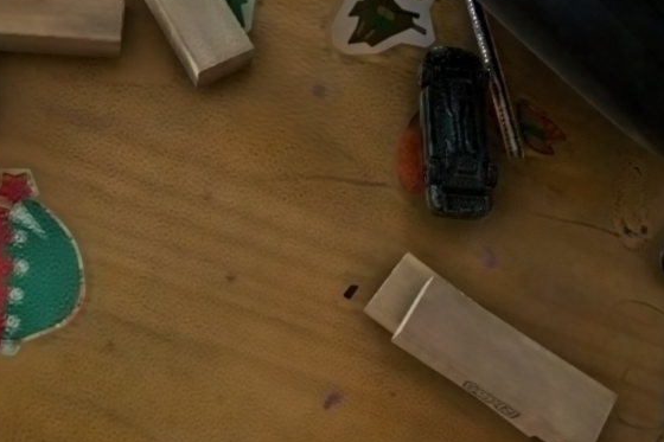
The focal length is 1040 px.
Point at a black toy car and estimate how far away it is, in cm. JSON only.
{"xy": [447, 130], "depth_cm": 39.5}
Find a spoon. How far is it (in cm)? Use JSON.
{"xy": [508, 119], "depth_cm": 41.6}
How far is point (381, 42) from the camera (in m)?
0.426
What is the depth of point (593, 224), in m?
0.413
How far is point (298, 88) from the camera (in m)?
0.413
